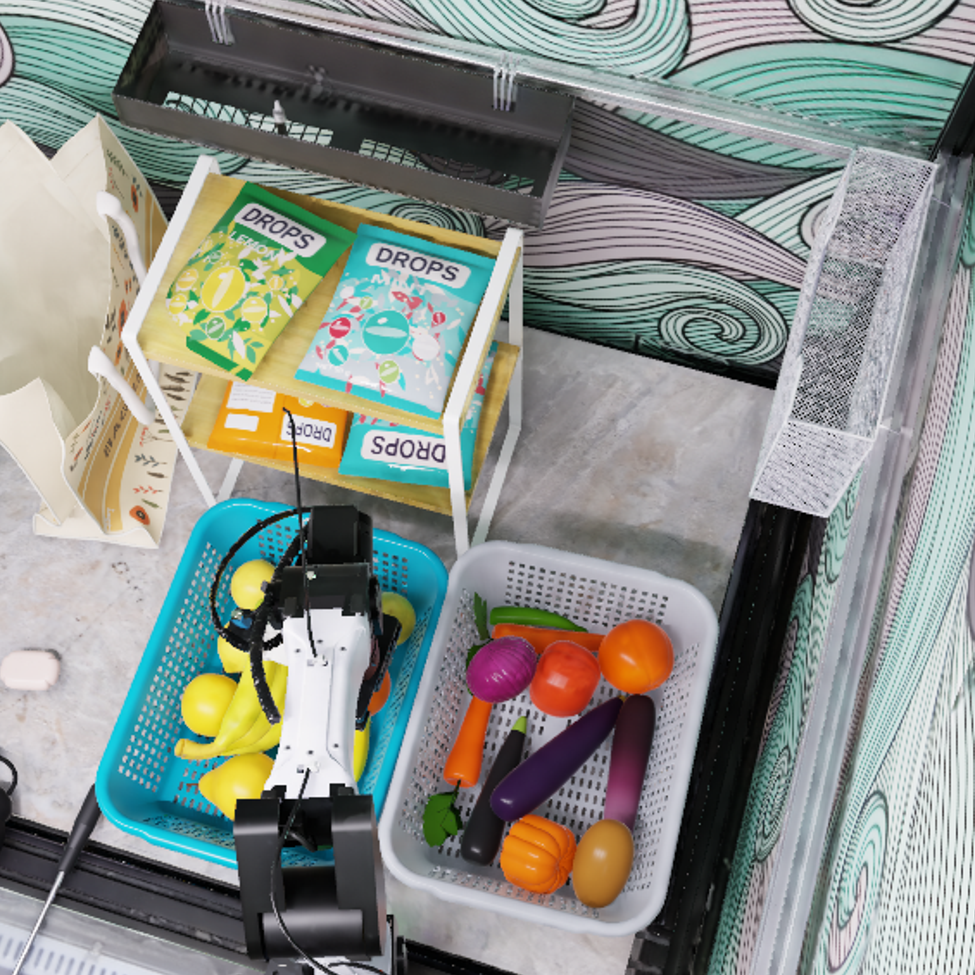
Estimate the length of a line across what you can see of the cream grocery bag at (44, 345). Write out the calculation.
True size ≈ 39.7 cm
Edge pixels: (37, 146), (52, 536)
Size in the image = √((52 − 37)² + (536 − 146)²) = 390 px
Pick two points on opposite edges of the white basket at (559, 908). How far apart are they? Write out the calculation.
True size ≈ 35.9 cm
Edge pixels: (508, 916), (598, 557)
Size in the image = √((598 − 508)² + (916 − 557)²) = 370 px
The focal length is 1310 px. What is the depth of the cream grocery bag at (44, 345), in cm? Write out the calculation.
Depth = focal length × true size ÷ size in the image = 1310 × 39.7 ÷ 390 = 133.4 cm
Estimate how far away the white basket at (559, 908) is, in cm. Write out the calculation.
Depth = focal length × true size ÷ size in the image = 1310 × 35.9 ÷ 370 = 127.1 cm
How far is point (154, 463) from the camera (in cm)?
145.2
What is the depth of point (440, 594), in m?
1.28
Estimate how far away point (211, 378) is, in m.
1.30
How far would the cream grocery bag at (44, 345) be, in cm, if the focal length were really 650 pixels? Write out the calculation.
Depth = focal length × true size ÷ size in the image = 650 × 39.7 ÷ 390 = 66.2 cm
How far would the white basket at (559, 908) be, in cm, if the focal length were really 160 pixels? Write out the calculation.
Depth = focal length × true size ÷ size in the image = 160 × 35.9 ÷ 370 = 15.5 cm
